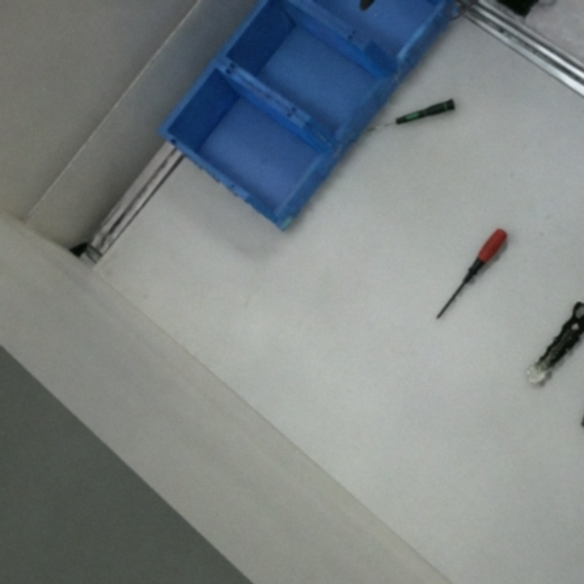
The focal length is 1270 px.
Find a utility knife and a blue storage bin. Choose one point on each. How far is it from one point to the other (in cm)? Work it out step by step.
Utility knife: pixel (574, 324), depth ≈ 188.8 cm
Blue storage bin: pixel (280, 157), depth ≈ 210.1 cm
Offset in the image plane ≈ 52.3 cm
Depth offset = 210.1 − 188.8 = 21.3 cm
Straight-line distance = √(offset in the image plane² + depth offset²) = √(52.3² + 21.3²) = 56.5 cm
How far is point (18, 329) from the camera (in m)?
1.222
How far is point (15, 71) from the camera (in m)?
1.834
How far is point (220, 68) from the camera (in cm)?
204.6
